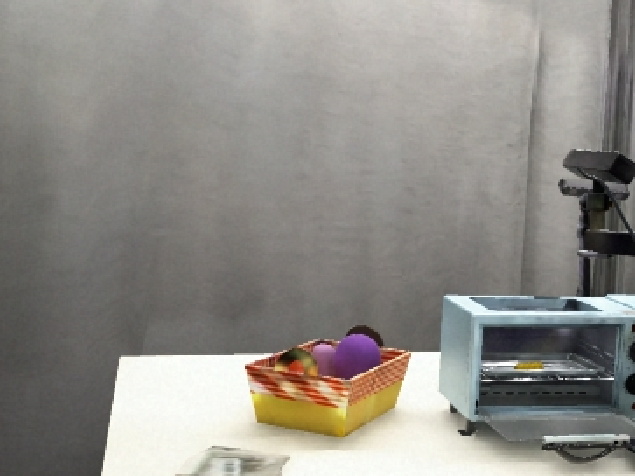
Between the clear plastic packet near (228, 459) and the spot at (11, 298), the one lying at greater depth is the spot at (11, 298).
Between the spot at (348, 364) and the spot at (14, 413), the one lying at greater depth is the spot at (14, 413).
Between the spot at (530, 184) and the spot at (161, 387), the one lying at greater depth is the spot at (530, 184).
